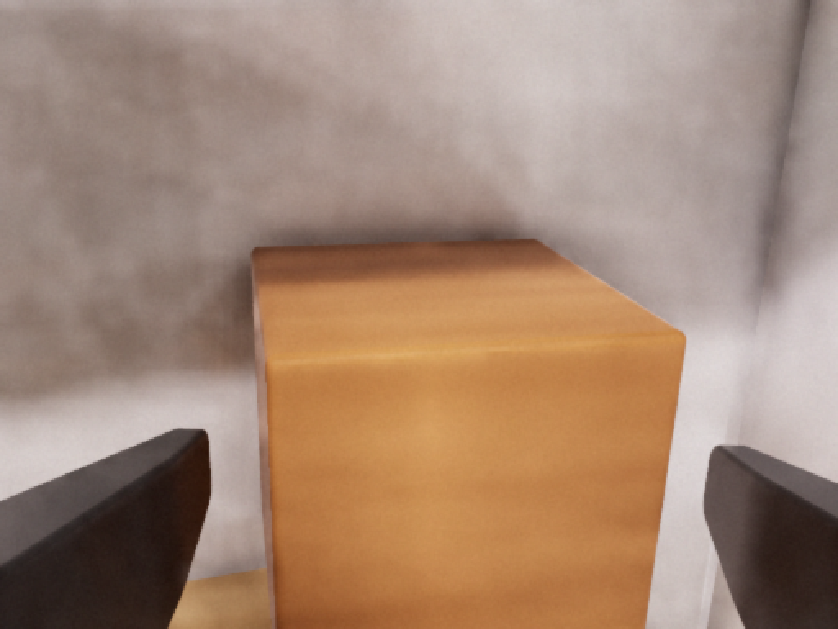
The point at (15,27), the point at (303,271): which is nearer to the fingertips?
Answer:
point at (303,271)
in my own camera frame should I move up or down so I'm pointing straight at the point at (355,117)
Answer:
up
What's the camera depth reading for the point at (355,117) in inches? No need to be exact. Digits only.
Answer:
5
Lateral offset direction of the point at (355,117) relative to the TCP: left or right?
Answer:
left
